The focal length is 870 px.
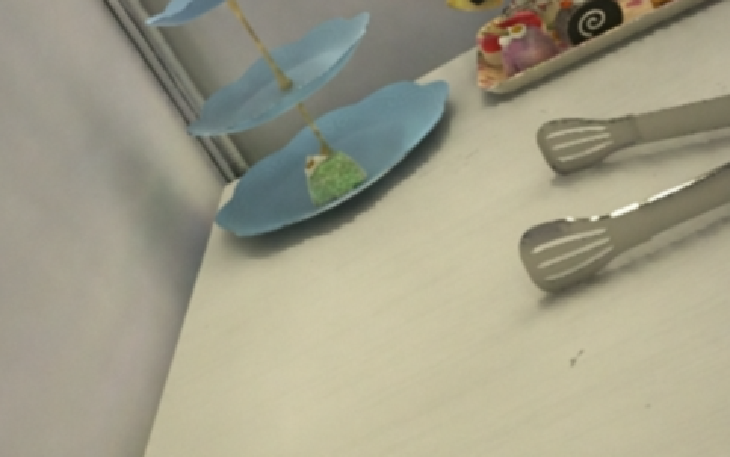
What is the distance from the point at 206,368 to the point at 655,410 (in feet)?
1.21

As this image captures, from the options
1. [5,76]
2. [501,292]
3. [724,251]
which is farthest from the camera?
[5,76]

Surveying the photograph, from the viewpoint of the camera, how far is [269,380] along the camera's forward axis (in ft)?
1.95

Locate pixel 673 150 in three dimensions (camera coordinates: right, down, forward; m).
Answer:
(0.202, -0.051, 0.567)

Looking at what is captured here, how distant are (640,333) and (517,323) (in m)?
0.08

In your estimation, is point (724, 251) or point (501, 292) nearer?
point (724, 251)

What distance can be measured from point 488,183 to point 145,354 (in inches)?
12.20

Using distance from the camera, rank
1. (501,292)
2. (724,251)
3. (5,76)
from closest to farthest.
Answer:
(724,251) < (501,292) < (5,76)

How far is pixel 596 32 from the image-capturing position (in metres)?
0.78

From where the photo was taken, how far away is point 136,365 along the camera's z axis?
69.5 centimetres

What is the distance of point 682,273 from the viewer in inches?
18.01

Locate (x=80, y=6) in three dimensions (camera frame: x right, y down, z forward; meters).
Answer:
(-0.312, -0.244, 0.961)

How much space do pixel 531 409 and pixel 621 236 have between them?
0.378 ft

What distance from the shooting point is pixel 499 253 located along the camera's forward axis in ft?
1.88

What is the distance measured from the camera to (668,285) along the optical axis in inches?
17.92

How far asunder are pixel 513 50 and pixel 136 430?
0.47 m

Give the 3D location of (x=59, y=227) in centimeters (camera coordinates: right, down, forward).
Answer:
(-23.9, -0.1, 68.8)

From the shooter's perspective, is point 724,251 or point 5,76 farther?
point 5,76

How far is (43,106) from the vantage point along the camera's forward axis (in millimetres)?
762

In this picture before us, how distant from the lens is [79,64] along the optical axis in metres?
0.88

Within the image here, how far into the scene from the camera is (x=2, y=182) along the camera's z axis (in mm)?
643

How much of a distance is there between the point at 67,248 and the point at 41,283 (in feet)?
0.20
